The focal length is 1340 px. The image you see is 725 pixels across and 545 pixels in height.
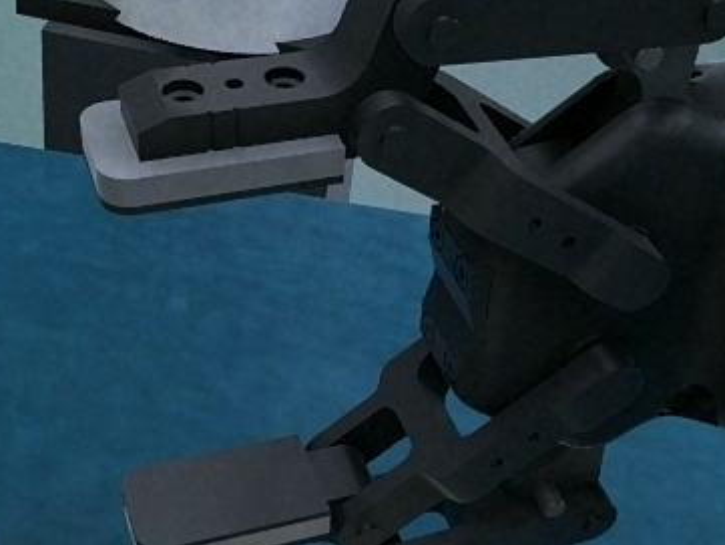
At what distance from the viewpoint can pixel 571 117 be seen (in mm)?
242

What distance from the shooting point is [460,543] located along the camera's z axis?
0.282 meters

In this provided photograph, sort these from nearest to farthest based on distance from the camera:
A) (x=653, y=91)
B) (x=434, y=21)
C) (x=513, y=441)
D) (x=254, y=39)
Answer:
1. (x=434, y=21)
2. (x=653, y=91)
3. (x=513, y=441)
4. (x=254, y=39)

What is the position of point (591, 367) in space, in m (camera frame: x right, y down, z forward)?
(0.044, 0.018, 0.254)

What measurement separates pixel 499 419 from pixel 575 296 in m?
0.029

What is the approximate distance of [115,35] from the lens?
25.10 inches

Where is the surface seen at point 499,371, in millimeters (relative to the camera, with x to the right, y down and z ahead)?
(26, 19, 253)

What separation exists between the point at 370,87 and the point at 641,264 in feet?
0.199

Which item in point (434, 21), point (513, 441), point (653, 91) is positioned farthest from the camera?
point (513, 441)

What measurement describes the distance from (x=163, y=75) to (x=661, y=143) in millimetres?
85

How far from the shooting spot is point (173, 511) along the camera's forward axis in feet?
0.854

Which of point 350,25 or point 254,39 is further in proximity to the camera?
point 254,39

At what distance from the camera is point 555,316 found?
24.9cm

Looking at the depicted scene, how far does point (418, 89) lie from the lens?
21.2 centimetres

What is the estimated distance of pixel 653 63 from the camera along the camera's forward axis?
0.218 meters

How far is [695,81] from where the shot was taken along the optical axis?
24.7 cm

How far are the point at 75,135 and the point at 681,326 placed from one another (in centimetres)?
45.4

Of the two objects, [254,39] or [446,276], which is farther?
[254,39]

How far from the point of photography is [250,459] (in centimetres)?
27.2

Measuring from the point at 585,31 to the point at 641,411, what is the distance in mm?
96

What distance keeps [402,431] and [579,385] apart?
0.152ft

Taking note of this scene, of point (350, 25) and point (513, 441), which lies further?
point (513, 441)

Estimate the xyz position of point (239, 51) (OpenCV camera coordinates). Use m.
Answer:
(-0.056, -0.101, 0.624)
